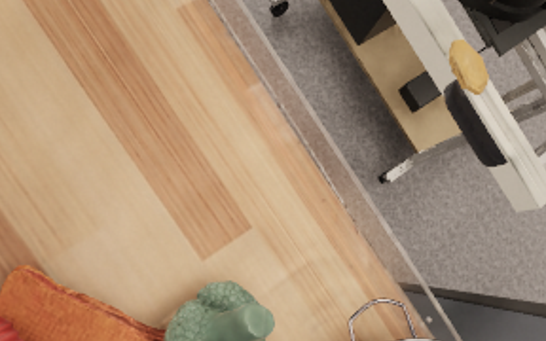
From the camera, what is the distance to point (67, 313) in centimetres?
16.7

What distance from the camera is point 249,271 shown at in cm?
19.4

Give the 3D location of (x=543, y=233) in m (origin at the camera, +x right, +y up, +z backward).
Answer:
(0.701, -0.167, -0.919)

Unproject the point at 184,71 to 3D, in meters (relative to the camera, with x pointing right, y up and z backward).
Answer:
(-0.044, 0.049, -0.211)

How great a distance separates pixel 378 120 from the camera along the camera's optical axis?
902mm

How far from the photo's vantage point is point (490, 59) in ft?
3.268

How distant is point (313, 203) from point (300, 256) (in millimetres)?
30

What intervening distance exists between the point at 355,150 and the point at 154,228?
0.733 m

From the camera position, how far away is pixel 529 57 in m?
0.269

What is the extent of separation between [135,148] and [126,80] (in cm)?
3.5

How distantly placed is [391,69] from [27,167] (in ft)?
2.539

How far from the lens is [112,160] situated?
0.639ft

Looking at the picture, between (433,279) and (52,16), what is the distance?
866 millimetres

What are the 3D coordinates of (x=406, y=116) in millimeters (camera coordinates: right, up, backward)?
(290, 109, -817)

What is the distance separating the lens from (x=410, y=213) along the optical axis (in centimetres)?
86.7

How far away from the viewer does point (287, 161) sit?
8.27 inches

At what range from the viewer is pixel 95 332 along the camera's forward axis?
0.547 feet
